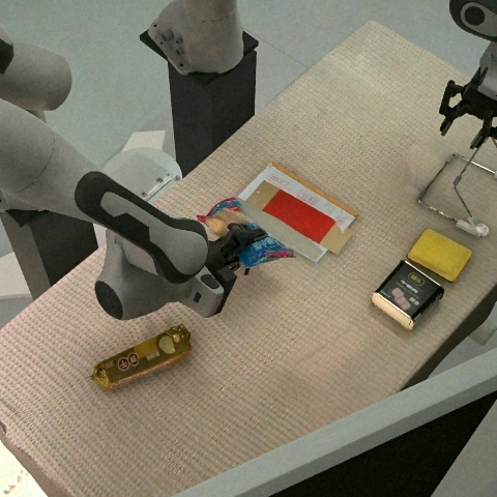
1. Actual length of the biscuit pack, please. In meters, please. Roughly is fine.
0.2 m
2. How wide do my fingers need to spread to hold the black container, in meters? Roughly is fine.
0.1 m
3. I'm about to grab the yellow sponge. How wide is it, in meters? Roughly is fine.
0.1 m
